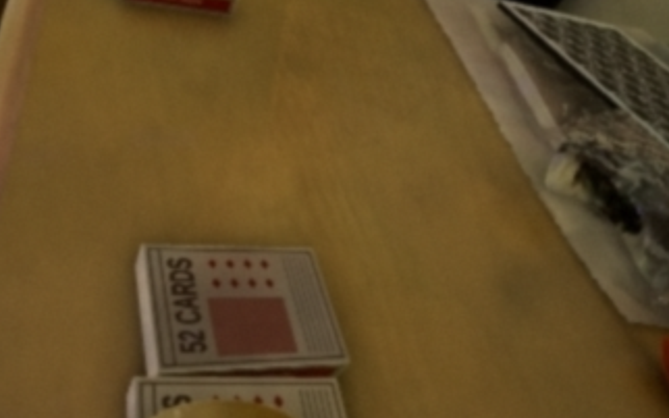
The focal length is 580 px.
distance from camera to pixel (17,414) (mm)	203
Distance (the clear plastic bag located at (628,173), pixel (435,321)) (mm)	193
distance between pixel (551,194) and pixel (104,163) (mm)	329
